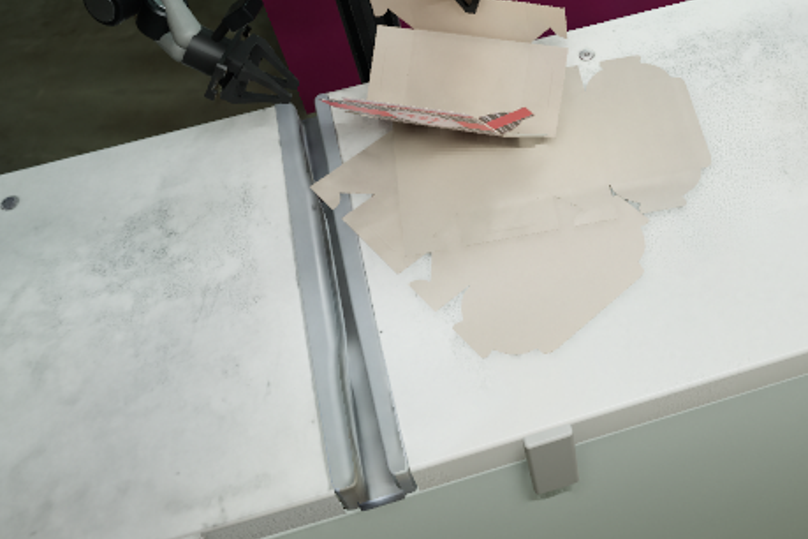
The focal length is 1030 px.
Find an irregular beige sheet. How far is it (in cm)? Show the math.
Position in the image: (643, 122)
Opposite edges: (398, 178), (699, 123)
Span in pixels = √((699 − 398)² + (178 − 123)²) = 306 px
Physical span ≈ 43.6 cm
Depth = focal length × physical span / span in pixels = 1030 × 43.6 / 306 = 146.8 cm
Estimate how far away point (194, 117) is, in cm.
275.4
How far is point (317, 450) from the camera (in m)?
1.213
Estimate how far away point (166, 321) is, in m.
1.343
